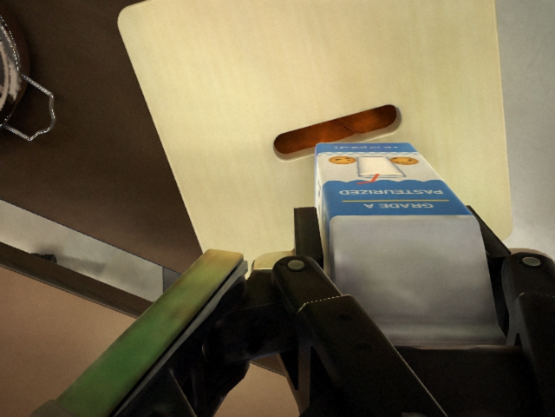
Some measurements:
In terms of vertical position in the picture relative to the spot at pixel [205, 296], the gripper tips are further up.
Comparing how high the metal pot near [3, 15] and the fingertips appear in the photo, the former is higher.
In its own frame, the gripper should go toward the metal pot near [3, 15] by 193 millimeters to the left and 63 millimeters up.
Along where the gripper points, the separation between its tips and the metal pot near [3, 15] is 151 millimeters.
